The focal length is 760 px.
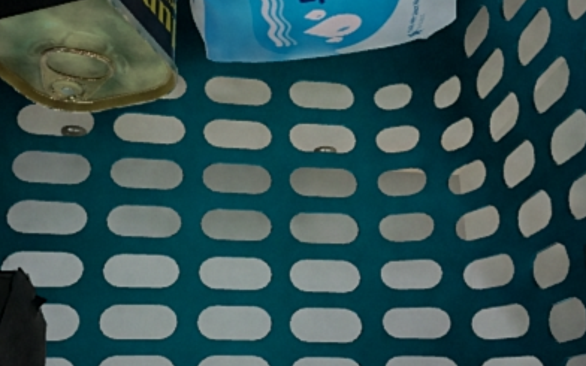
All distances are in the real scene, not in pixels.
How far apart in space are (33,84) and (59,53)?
2.3cm

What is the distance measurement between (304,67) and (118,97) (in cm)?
8.0

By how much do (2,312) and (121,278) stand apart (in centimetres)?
29.8

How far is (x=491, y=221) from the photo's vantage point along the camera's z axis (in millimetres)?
412

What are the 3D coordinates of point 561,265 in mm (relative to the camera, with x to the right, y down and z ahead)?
(121, 37, 338)

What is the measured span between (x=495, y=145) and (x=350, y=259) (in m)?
0.069

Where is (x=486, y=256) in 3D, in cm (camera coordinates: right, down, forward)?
(7.0, 2.6, 27.2)

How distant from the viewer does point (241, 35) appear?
22.2 cm

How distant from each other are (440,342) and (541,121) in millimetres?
90

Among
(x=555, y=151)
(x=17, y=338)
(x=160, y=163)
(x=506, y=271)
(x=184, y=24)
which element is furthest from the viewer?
(x=160, y=163)

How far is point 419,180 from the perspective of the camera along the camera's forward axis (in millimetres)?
455

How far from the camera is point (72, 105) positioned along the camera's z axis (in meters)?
0.271

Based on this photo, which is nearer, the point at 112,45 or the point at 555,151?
the point at 112,45

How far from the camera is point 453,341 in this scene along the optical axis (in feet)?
0.900

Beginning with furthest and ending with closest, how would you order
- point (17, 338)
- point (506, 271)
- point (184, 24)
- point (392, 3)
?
point (506, 271) > point (184, 24) > point (392, 3) > point (17, 338)

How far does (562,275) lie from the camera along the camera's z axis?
0.336 meters

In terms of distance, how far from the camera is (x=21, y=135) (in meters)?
0.279

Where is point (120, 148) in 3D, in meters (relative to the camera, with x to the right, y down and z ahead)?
(-0.065, -0.013, 0.287)

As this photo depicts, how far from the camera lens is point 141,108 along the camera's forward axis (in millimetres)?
293

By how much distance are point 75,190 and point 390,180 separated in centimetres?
22.1

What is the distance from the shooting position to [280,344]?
10.87 inches

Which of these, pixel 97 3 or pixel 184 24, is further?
pixel 184 24

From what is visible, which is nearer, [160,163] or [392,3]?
[392,3]
